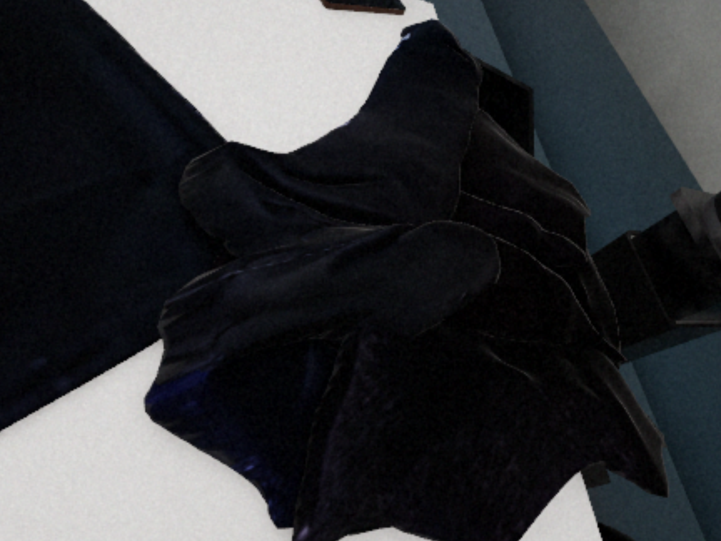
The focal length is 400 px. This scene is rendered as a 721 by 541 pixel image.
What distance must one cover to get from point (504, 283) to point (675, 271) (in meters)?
0.249

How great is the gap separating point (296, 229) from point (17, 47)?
0.987ft

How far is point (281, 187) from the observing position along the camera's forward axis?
356 millimetres

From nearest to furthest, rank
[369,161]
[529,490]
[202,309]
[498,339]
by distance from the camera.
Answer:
[202,309], [529,490], [498,339], [369,161]

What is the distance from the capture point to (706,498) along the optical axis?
1262 mm

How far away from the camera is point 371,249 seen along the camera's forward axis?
283 mm

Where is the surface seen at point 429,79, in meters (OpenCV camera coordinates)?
(0.106, -0.282, 0.567)

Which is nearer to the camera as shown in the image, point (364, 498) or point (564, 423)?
point (364, 498)

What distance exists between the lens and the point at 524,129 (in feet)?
4.105

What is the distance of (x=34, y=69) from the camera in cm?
38.5

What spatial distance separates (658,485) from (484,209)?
0.290m

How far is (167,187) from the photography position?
1.269 ft

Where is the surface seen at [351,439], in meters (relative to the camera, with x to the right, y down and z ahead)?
(-0.004, 0.116, 0.280)

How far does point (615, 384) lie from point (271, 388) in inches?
12.86

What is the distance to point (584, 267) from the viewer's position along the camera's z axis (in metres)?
0.458

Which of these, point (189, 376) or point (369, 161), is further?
point (369, 161)

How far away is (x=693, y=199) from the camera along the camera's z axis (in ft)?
1.353
